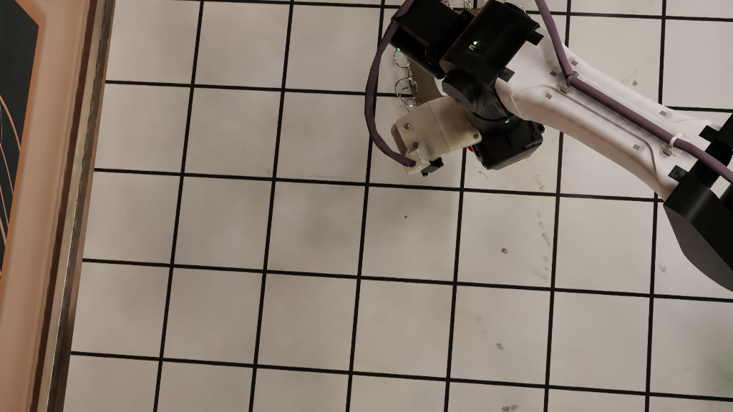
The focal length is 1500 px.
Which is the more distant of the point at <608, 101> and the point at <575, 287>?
point at <575, 287>
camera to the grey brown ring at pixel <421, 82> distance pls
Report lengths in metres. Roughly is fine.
1.6
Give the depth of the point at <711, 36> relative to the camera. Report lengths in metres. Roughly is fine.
1.6
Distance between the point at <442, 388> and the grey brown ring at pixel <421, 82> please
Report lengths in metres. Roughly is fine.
0.3
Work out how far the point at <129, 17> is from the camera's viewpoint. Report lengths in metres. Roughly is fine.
1.7
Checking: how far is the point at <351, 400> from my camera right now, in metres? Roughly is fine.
1.5
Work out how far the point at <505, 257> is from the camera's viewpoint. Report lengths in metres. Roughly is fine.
1.6
